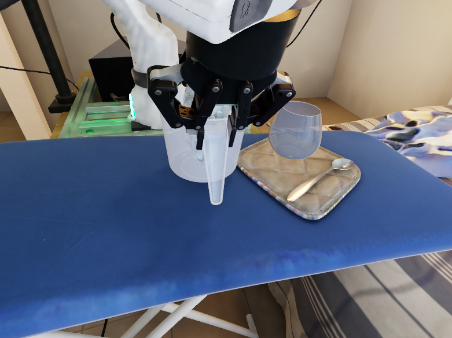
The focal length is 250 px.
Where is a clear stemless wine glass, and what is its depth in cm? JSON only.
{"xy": [286, 132], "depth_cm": 42.9}
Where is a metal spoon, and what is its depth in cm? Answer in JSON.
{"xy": [293, 193], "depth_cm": 38.8}
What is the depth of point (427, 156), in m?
0.858
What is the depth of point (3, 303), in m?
0.227
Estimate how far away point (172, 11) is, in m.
0.097
